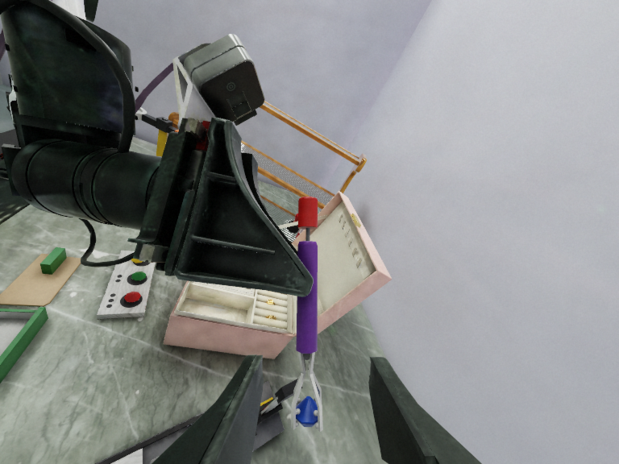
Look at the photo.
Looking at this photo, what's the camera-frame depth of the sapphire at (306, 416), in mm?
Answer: Somewhere near 130 millimetres.
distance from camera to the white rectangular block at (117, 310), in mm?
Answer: Roughly 300 millimetres from the viewpoint.
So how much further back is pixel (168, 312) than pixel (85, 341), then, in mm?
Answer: Depth difference is 71 millimetres.
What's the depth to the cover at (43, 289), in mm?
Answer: Approximately 287 millimetres.
